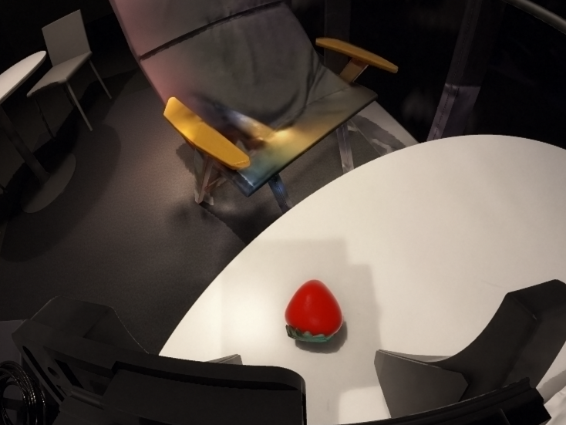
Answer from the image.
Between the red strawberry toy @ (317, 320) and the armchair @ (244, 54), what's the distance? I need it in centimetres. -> 100.1 cm or so.
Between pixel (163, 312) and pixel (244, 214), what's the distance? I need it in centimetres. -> 52.0 cm or so.
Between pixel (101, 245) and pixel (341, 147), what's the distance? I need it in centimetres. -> 117.2 cm or so.
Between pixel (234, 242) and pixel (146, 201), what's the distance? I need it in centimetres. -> 52.5 cm or so.
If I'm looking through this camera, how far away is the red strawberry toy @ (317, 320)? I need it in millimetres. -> Depth: 196 mm.
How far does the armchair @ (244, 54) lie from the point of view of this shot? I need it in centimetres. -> It's roughly 93.5 cm from the lens.
